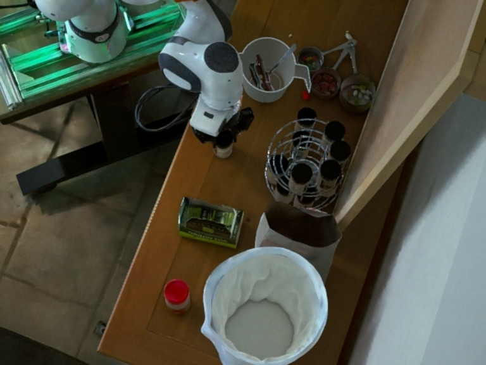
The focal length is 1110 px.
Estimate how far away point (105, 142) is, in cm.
319.3
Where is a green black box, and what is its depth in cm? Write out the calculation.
Position in the image: (228, 222)
Opposite edges: (204, 241), (213, 204)
Size in pixels = √((213 - 204)² + (241 - 204)²) = 38 px
True size ≈ 8.7 cm
Distance from the camera = focal length · true size / size in pixels = 1110 · 8.7 / 38 = 254.1 cm
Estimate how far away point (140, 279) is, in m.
2.49
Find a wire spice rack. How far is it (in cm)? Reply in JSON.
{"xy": [312, 163], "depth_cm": 257.7}
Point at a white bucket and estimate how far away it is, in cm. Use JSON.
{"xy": [285, 319], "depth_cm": 246.2}
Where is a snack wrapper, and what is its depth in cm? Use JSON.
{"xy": [258, 69], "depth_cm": 256.3}
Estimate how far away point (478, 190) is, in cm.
150.3
